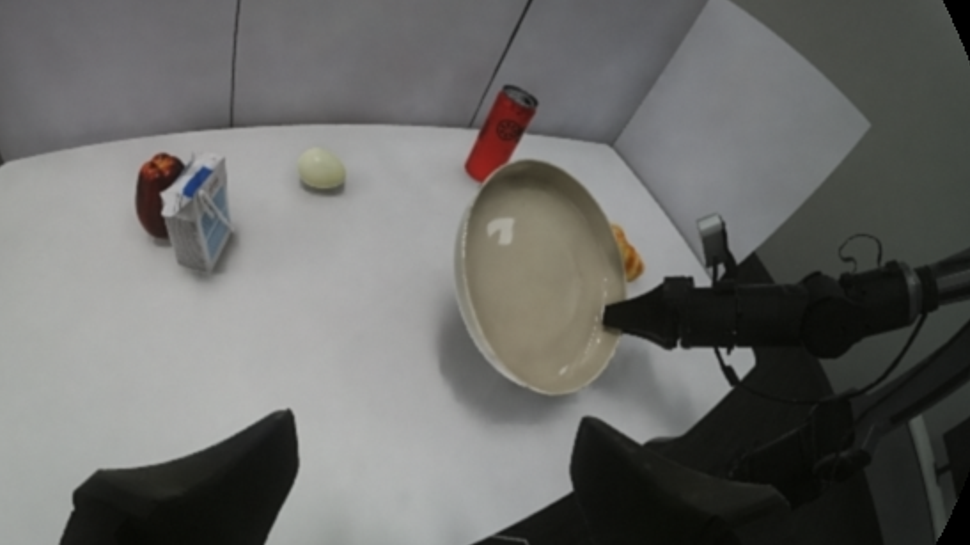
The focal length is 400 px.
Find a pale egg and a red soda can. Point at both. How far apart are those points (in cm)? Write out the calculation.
Pale egg: pixel (318, 164), depth ≈ 44.6 cm
Red soda can: pixel (513, 98), depth ≈ 48.6 cm
Offset across the image ≈ 26.1 cm
Depth offset = 48.6 − 44.6 = 4.0 cm
Straight-line distance = √(offset across the image² + depth offset²) = √(26.1² + 4.0²) = 26.4 cm
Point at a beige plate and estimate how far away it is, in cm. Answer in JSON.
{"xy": [524, 215], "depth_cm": 36.2}
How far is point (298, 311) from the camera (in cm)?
37.6
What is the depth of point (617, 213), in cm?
67.3
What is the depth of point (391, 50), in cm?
49.9
